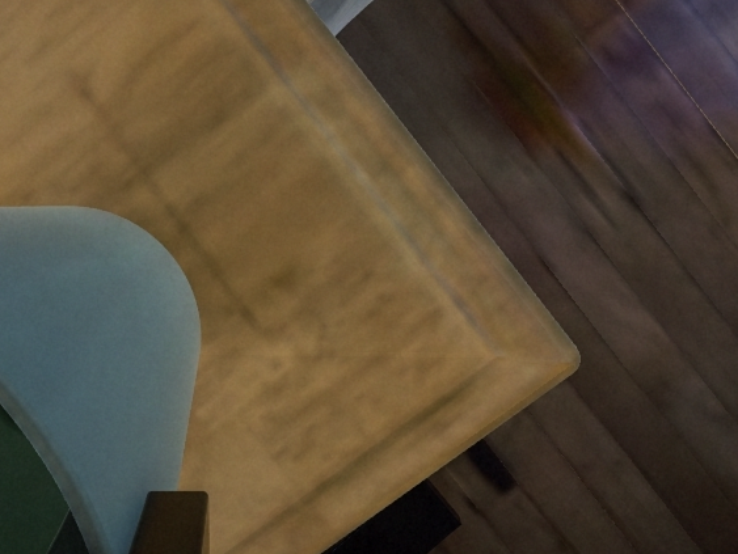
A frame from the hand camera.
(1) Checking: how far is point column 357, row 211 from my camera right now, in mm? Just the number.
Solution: 269
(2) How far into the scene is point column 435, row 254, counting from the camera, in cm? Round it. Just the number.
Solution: 27
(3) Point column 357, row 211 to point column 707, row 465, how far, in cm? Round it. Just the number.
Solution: 103
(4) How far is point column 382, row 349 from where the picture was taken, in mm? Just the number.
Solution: 273
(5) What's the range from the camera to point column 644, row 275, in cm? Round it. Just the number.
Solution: 118
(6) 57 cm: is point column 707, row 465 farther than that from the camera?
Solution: Yes
